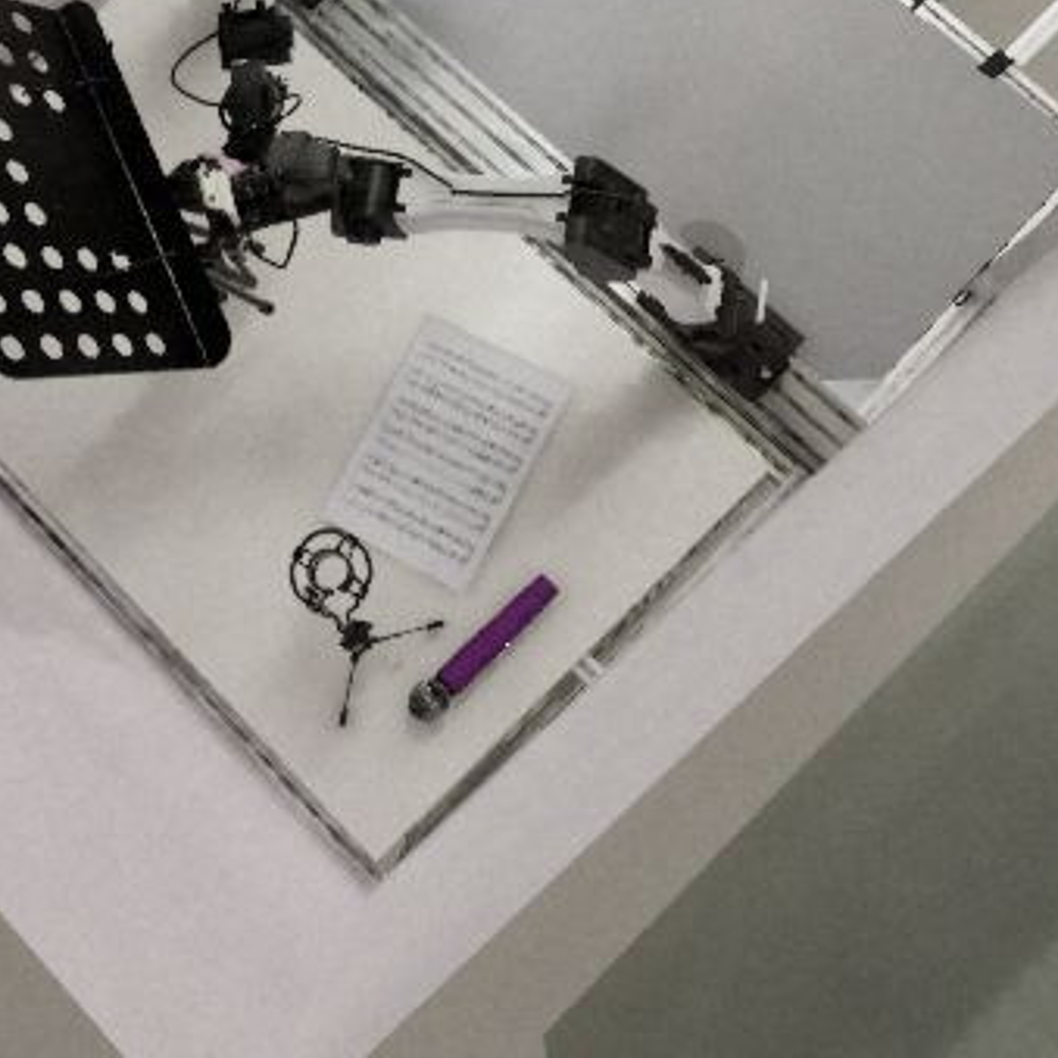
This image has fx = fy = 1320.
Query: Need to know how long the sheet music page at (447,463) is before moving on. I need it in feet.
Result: 1.0 feet
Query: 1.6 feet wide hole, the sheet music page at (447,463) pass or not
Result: yes
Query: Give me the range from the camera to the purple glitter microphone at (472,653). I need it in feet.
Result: 5.4 feet
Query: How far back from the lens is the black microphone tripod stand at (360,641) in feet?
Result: 4.9 feet
